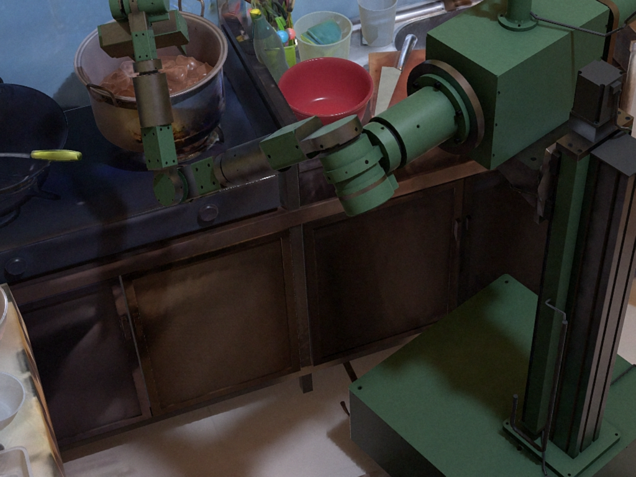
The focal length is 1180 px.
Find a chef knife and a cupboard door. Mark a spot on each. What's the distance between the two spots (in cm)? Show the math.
Chef knife: at (387, 86), depth: about 244.7 cm
Cupboard door: at (181, 336), depth: about 259.4 cm
Difference in the image plane: about 69.5 cm
Depth difference = 259.4 - 244.7 = 14.7 cm
Distance = sqrt(difference in the image plane^2 + depth difference^2) = sqrt(69.5^2 + 14.7^2) = 71.0 cm
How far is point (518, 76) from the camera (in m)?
1.887
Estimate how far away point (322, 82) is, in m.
2.512
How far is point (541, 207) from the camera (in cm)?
201.6
